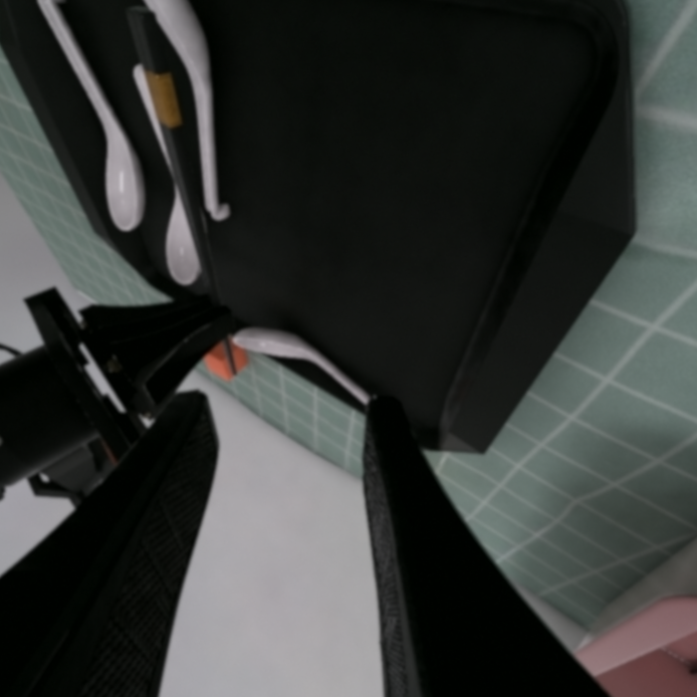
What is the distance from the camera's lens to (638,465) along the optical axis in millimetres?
236

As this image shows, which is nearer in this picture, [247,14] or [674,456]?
[247,14]

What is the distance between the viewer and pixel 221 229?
0.319m

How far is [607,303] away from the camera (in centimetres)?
18.6

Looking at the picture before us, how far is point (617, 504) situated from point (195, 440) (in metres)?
0.287

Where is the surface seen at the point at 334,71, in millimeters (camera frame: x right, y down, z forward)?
(-7, -129, 185)

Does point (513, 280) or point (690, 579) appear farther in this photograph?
point (690, 579)

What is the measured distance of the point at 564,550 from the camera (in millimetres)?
335

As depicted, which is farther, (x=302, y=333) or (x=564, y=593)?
(x=564, y=593)

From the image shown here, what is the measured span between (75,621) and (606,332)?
21.9 cm

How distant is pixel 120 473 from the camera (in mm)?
70

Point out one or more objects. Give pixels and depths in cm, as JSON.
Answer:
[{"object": "white spoon", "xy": [127, 205], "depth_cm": 34.1}]

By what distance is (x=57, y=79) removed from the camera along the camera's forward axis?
294mm

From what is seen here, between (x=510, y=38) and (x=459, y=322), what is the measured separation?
0.448ft

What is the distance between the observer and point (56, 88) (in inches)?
11.68

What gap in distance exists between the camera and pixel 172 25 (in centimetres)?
18.4

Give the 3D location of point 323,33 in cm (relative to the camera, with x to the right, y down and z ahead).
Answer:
(-1.1, -14.1, 17.7)

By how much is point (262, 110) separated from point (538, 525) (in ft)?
1.188
